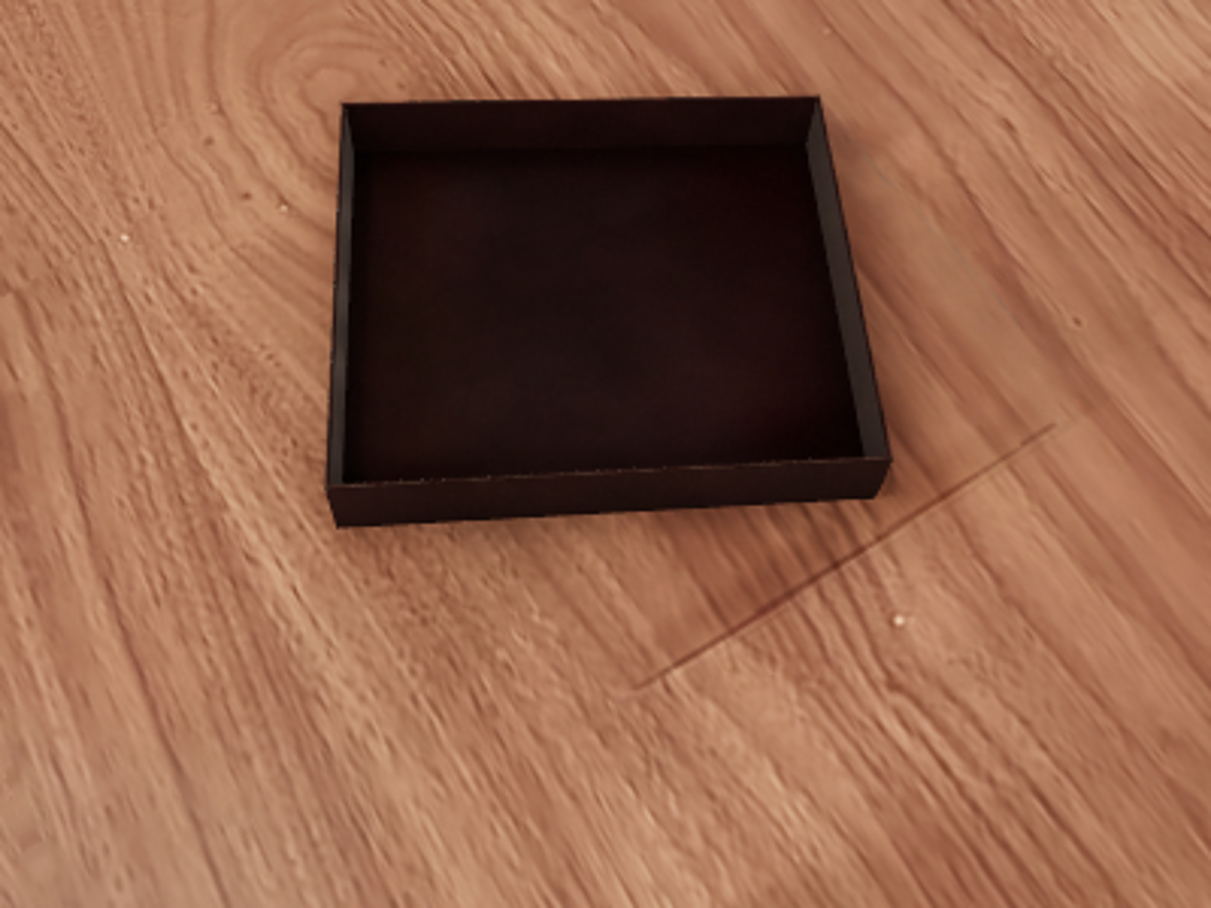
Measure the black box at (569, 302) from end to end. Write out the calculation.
Real span ≈ 13.7 cm
Edge pixels: (333, 316), (859, 287)
Span in pixels = √((859 − 333)² + (316 − 287)²) = 527 px
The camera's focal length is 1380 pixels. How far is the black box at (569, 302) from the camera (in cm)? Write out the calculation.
Distance = focal length × real span / span in pixels = 1380 × 13.7 / 527 = 35.9 cm
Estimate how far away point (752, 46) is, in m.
0.422
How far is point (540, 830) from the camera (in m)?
0.296
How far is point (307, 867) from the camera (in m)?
0.288
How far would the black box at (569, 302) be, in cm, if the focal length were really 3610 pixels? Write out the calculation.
Distance = focal length × real span / span in pixels = 3610 × 13.7 / 527 = 93.8 cm
